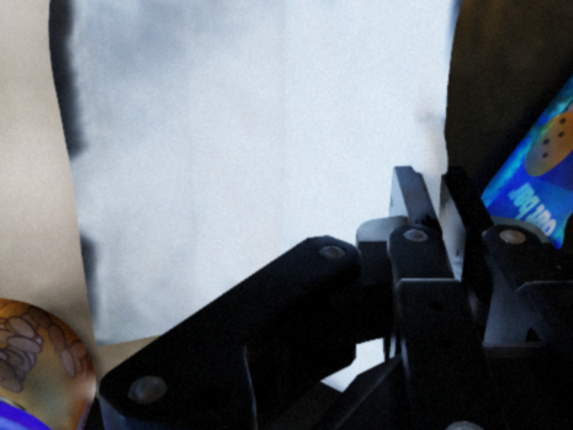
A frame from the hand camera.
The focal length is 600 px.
Input: Okay, point (308,334) versus point (21,320): which one's closer to the camera?
Output: point (308,334)
Input: I'd like the distance from the camera to point (288,91). Answer in centimetres. Just the number.
Output: 22.2
Input: Depth estimate for point (111,323), please. Answer in centimetres. Just the number.
Output: 25.0
Input: Give me the depth of point (192,208). Answer in centimetres. Just the number.
Output: 24.8
Input: Where along the depth axis is point (102,373), counting from the camera in centimetres? Just the number.
Output: 28.5
Input: please estimate depth for point (146,285)
Answer in centimetres. Just the number.
Output: 25.1
Input: Quick check: how far is point (102,373) from point (111,323) in centimetres? Just the number.
Output: 4.8
Input: distance point (288,91) and point (21,320)
Answer in centimetres. Just the number.
Output: 15.1
